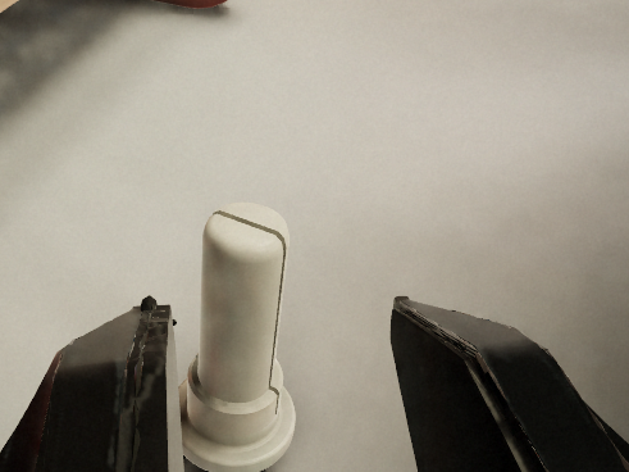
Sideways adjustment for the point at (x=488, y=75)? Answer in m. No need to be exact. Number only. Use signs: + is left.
-0.11
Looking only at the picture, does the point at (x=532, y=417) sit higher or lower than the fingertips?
Lower.
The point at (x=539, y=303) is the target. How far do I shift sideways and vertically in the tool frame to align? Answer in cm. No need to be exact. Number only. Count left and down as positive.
(-8, 6)
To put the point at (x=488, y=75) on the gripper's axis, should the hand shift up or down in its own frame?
down
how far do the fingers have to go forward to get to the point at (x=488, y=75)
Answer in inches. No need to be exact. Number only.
8
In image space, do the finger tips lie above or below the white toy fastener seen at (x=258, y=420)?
Above.
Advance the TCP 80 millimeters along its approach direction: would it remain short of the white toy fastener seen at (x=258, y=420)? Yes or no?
No.
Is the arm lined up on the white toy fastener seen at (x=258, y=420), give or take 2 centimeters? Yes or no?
No.
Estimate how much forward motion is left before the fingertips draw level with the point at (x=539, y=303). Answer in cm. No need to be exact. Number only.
9
